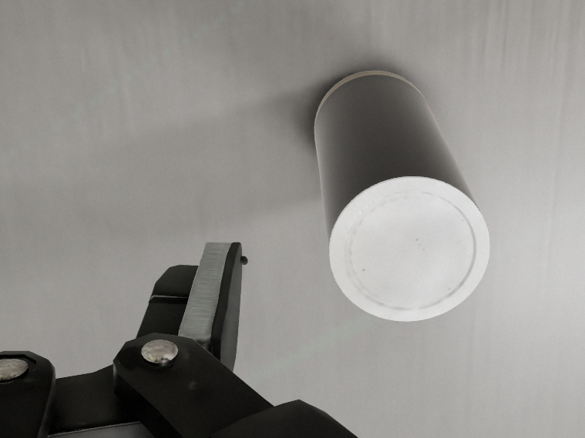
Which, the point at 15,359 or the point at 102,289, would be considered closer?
the point at 15,359

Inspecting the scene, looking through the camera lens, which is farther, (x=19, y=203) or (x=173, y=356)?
(x=19, y=203)

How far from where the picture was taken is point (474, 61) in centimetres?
27.1

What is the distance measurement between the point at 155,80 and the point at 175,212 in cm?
5.0

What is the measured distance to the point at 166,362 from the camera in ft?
0.342

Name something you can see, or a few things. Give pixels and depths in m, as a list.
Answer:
- black spice jar (363,120): 0.232 m

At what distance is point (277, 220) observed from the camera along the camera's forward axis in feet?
0.978

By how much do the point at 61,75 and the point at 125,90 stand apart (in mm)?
22

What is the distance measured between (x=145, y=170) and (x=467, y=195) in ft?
0.434

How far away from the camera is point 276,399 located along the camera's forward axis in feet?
1.101

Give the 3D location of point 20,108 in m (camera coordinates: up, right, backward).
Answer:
(0.038, -0.094, -0.278)

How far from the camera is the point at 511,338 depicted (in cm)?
32.3

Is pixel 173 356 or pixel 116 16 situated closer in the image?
pixel 173 356

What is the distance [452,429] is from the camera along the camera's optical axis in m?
0.343

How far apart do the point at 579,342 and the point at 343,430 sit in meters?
0.261

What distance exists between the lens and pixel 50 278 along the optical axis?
30.9cm

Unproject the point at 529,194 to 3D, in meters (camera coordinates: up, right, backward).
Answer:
(0.009, 0.086, -0.294)

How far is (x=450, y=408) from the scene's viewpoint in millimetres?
338
